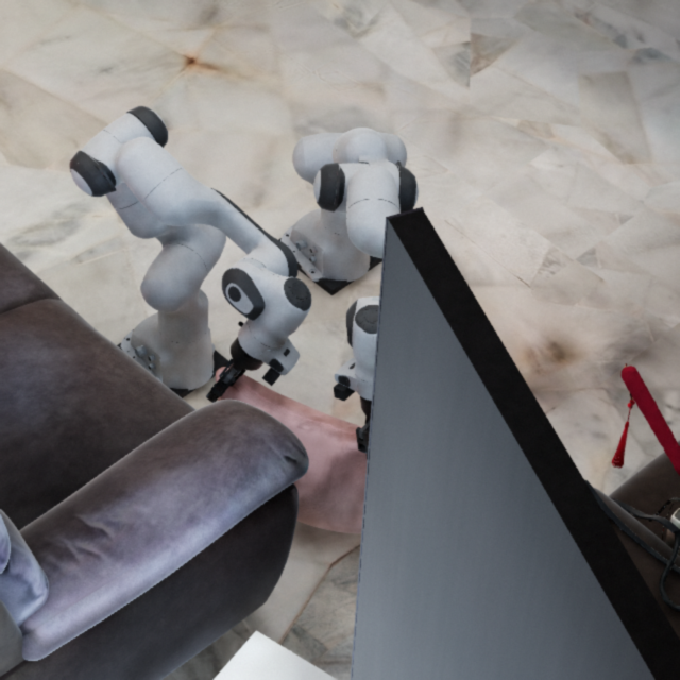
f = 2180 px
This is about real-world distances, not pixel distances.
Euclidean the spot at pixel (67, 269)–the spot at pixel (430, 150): 0.98 m
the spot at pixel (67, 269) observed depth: 5.08 m
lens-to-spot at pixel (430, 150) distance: 5.43 m
